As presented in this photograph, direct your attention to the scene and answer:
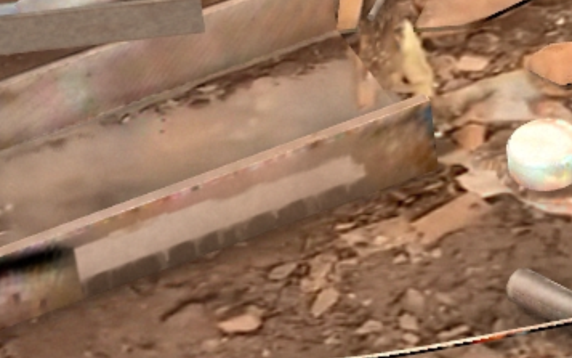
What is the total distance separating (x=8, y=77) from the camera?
6.274ft

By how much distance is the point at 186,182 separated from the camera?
183.7cm

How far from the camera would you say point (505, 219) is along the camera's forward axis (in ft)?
6.09

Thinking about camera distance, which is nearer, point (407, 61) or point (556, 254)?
point (556, 254)

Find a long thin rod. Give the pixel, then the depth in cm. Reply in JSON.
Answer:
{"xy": [561, 323], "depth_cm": 176.9}

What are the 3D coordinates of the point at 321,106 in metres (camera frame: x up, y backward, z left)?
(0.033, -1.923, -0.016)

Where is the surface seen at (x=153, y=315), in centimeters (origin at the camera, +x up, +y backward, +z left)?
(-6.0, -183.3, 5.8)

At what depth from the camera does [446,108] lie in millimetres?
1922

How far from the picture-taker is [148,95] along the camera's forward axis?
1944 millimetres

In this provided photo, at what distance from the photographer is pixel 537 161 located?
186.0cm

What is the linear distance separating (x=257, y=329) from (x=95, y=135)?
0.520ft

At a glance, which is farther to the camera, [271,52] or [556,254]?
[271,52]

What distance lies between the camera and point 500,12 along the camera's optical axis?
6.462 feet

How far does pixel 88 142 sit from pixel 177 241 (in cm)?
9.7

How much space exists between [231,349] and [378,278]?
7.5cm

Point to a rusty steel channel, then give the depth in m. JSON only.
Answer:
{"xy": [4, 225], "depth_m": 1.884}

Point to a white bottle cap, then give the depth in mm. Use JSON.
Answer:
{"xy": [542, 158], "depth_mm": 1861}

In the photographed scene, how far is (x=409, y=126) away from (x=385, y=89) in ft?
0.25

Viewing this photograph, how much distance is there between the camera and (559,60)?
6.318ft
